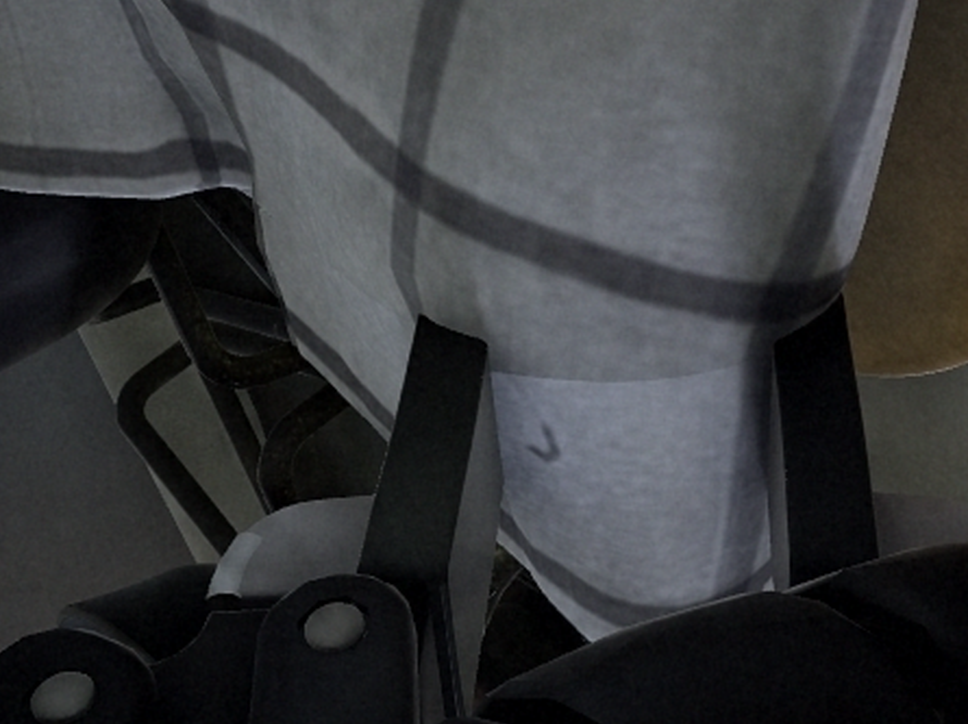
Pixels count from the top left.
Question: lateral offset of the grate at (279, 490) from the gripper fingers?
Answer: left 92 millimetres

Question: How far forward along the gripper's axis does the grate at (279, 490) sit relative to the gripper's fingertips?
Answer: ~145 millimetres

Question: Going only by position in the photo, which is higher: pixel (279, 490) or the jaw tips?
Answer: the jaw tips

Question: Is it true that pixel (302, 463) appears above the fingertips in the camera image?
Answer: no

